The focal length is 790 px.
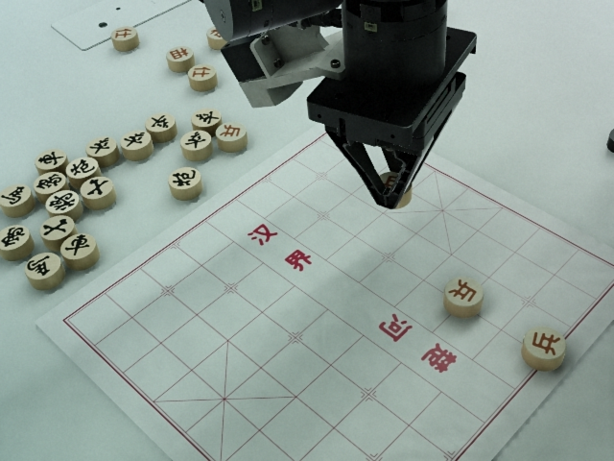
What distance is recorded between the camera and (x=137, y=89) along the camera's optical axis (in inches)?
27.43

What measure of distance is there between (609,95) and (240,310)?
14.18 inches

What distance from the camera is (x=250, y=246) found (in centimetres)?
55.4

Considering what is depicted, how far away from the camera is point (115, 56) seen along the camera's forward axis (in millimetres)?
736

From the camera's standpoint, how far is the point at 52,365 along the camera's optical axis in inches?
19.57

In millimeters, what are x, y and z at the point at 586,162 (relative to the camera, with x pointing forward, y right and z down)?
(595, 210, -51)

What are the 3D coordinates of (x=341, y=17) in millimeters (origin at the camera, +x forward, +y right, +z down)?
(446, 19, -120)

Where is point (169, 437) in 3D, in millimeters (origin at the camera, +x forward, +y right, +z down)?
(454, -79, 119)

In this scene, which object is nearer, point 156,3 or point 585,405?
point 585,405

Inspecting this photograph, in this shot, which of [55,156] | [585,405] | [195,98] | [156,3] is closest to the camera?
[585,405]

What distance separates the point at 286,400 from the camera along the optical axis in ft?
1.528

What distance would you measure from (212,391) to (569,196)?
0.291 meters

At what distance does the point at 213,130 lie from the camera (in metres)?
0.638

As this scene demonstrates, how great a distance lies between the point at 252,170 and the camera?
609 mm

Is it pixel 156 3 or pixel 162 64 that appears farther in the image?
pixel 156 3

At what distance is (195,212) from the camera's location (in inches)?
22.88

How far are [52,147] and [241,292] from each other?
233mm

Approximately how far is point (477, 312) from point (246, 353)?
14.7 cm

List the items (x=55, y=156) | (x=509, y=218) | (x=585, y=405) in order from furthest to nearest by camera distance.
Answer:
(x=55, y=156), (x=509, y=218), (x=585, y=405)

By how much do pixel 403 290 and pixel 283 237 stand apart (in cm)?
9.5

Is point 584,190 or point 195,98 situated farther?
point 195,98

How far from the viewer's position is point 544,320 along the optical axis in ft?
1.621

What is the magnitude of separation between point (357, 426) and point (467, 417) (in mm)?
63
